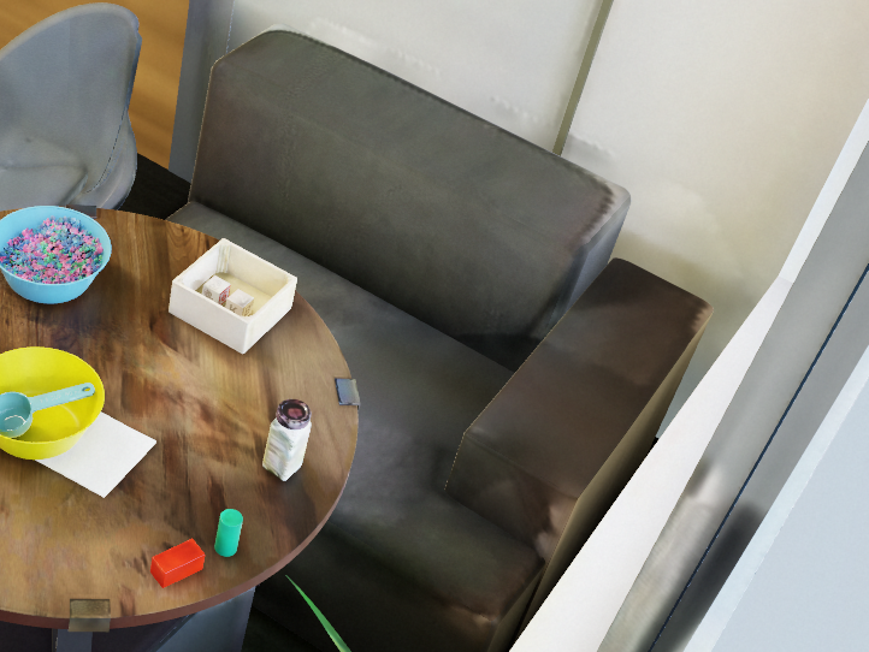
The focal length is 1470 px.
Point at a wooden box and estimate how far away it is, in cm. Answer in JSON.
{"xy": [248, 274], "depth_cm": 217.8}
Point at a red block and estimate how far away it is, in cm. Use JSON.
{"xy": [175, 567], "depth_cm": 176.6}
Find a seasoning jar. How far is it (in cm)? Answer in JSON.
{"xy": [282, 463], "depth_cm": 190.8}
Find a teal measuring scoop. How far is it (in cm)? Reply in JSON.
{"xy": [15, 415], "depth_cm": 193.1}
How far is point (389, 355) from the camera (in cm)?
304.8
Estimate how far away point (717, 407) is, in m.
2.47
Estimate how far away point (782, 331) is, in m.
1.36
